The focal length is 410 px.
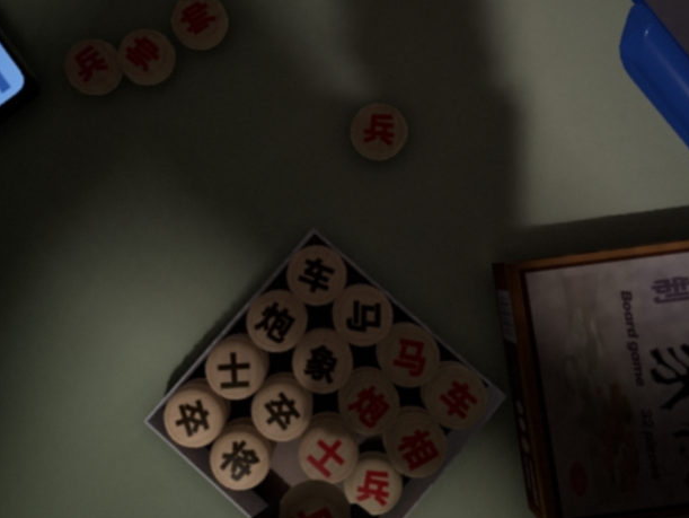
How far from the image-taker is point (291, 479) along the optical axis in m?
0.197

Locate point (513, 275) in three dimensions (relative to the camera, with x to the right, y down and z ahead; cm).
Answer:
(7.4, 0.7, 18.5)

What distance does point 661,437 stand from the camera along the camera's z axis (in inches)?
7.42

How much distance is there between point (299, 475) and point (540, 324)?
0.424ft

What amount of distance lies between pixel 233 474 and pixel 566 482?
5.58 inches

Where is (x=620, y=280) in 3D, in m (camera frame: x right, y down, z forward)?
(0.120, 0.009, 0.188)

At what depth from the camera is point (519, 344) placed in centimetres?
18.7

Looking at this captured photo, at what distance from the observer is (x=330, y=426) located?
0.598ft

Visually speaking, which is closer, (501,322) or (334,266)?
(334,266)

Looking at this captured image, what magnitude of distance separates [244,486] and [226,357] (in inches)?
2.17

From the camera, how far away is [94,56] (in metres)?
0.185

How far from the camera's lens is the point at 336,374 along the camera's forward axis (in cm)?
18.2

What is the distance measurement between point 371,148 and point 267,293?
8.3 centimetres

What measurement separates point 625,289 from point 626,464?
2.92 inches

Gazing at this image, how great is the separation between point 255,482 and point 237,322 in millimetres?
68

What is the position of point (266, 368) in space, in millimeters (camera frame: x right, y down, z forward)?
(-36, 50, 190)

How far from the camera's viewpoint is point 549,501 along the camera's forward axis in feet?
0.611

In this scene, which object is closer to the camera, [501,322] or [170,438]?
[170,438]

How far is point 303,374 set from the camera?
0.594 feet

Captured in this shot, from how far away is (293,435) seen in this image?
0.181 metres
